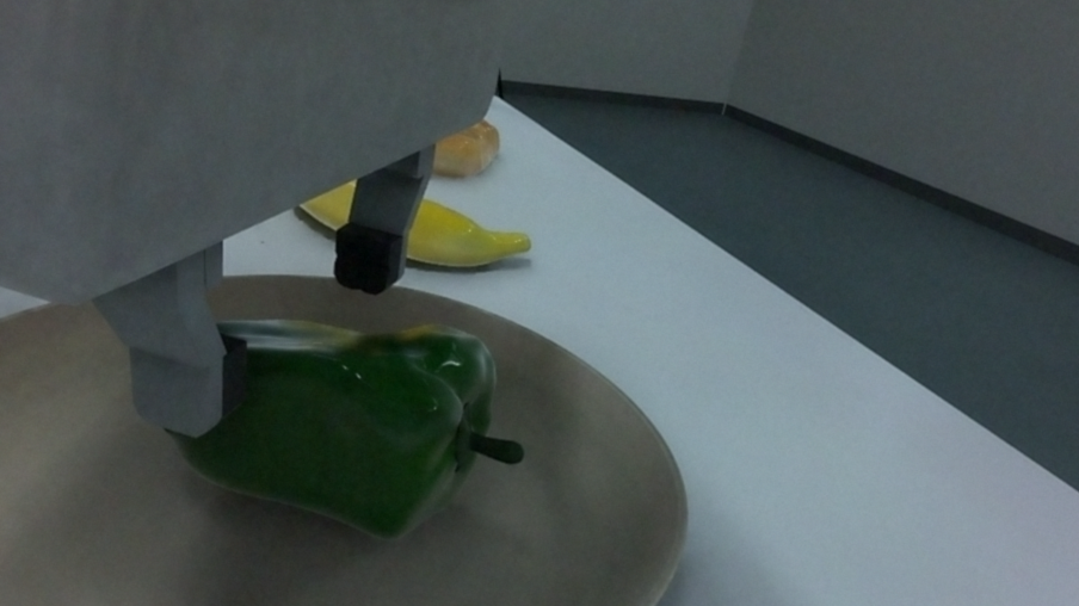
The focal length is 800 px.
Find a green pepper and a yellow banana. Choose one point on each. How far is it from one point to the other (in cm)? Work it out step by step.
Green pepper: at (337, 394), depth ≈ 18.3 cm
Yellow banana: at (466, 241), depth ≈ 42.8 cm
Offset in the image plane ≈ 8.4 cm
Depth offset = 42.8 − 18.3 = 24.5 cm
Distance = √(offset in the image plane² + depth offset²) = √(8.4² + 24.5²) = 25.9 cm
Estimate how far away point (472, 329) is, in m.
0.32
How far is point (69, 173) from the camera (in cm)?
9.5
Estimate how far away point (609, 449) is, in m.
0.28
